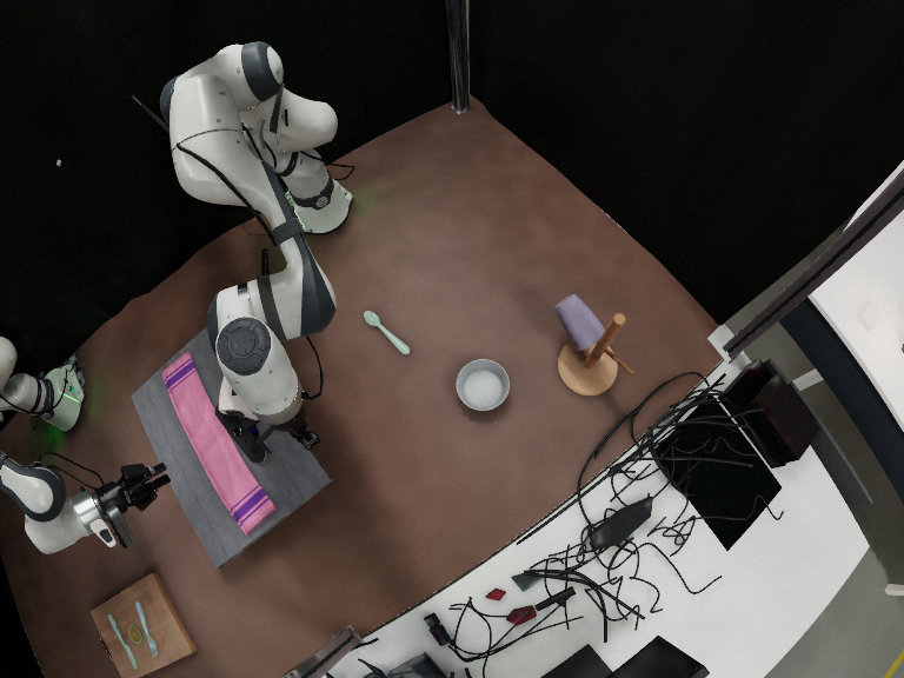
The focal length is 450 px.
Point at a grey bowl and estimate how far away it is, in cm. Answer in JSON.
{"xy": [486, 377], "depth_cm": 104.6}
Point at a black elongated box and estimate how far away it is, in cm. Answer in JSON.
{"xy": [607, 534], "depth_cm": 87.3}
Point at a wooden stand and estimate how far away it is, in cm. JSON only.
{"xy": [585, 374], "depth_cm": 102.5}
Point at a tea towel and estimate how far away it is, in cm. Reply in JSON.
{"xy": [244, 490], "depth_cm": 89.0}
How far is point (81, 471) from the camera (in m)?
1.022
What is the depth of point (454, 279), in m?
1.149
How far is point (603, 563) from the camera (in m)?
0.863
